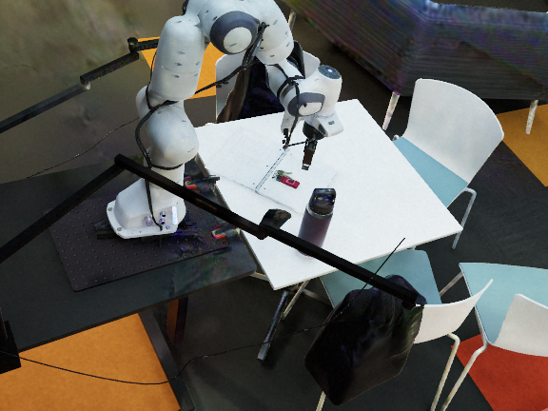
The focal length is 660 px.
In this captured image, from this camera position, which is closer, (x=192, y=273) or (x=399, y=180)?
(x=192, y=273)

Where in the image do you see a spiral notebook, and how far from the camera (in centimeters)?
[244, 156], 239.5 centimeters

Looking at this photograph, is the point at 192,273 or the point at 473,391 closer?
the point at 192,273

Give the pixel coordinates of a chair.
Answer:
(538,304)

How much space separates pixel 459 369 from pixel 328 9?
84.56 inches

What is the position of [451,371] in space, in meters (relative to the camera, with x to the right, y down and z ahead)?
(0.755, 0.707, 2.788)

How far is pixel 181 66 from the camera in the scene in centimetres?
154.4

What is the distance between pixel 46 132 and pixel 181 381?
1566mm

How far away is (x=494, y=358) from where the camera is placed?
9.416 ft

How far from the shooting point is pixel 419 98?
2920 millimetres

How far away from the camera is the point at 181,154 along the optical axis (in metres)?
1.644

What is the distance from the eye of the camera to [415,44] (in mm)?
3403

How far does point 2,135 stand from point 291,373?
183.4cm

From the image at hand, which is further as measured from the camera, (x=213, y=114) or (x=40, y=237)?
(x=213, y=114)

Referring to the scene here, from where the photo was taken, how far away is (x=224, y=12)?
1479 mm

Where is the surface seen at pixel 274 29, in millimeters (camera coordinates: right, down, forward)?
(1, -421, 1583)

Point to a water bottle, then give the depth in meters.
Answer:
(311, 225), 2.000 meters

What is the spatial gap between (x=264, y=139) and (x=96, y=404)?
1.147 metres

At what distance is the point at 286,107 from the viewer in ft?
6.024

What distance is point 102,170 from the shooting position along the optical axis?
2.101 meters
